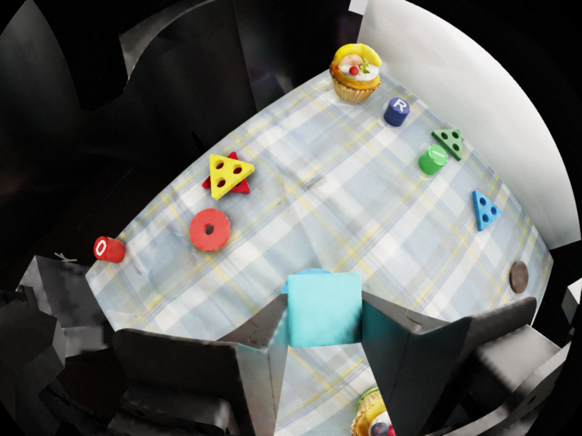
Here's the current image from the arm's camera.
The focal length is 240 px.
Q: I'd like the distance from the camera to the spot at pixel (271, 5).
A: 40.1 cm
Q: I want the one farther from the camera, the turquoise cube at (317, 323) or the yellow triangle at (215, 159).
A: The yellow triangle
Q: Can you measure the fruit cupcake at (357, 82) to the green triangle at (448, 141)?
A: 14.6 cm
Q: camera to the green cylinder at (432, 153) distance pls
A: 22.8 cm
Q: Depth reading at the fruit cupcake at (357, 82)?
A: 24.2 cm
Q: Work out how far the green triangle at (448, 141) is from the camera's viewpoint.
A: 25.8 cm
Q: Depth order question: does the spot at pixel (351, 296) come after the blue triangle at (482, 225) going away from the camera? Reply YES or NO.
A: NO
